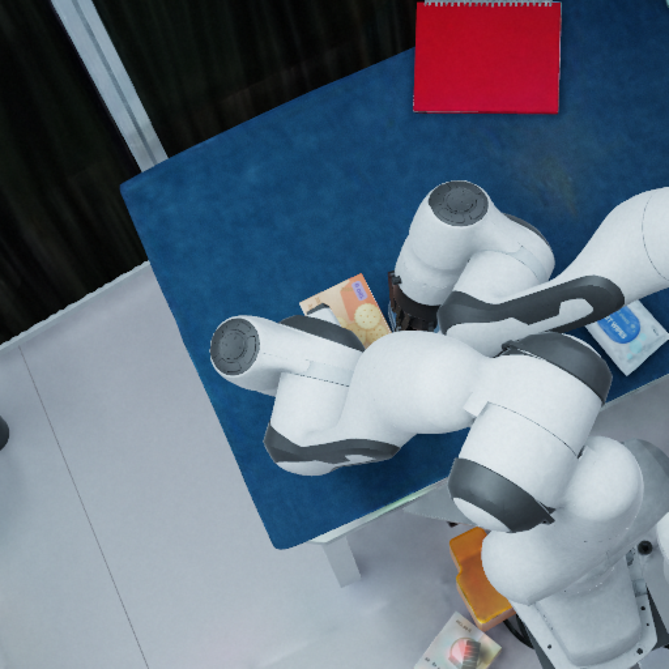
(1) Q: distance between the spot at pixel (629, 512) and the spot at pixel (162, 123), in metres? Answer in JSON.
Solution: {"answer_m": 1.23}
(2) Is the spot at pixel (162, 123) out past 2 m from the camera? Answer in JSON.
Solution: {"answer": true}
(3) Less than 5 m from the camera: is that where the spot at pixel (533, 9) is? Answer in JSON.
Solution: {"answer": true}
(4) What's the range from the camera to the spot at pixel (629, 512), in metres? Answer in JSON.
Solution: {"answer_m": 2.14}
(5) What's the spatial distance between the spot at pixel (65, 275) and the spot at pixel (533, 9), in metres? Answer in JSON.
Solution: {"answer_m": 0.94}
